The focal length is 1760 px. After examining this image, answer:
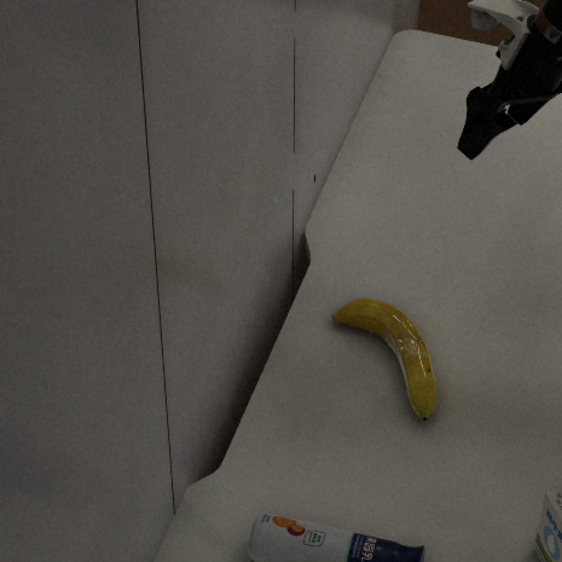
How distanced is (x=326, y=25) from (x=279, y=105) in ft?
0.539

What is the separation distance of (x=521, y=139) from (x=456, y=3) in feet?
4.610

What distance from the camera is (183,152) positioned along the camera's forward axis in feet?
5.111

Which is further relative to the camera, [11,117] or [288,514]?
[288,514]

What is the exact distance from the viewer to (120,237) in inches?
56.96

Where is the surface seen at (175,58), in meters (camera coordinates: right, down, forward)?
(-0.088, -0.185, 1.471)

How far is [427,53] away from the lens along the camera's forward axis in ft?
7.669

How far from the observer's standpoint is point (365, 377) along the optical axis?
6.475ft

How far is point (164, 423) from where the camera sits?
5.661 ft

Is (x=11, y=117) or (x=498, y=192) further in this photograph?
(x=498, y=192)

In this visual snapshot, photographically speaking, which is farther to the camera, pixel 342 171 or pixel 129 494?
pixel 342 171

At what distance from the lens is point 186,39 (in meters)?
1.486

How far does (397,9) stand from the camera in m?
2.339

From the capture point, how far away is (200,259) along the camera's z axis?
5.576 feet

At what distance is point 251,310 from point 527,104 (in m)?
0.378

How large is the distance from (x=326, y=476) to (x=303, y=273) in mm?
386

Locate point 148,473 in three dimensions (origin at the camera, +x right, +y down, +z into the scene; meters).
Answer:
(-0.129, 0.187, 1.711)

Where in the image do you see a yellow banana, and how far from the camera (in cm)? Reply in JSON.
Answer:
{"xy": [422, 384], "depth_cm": 192.9}
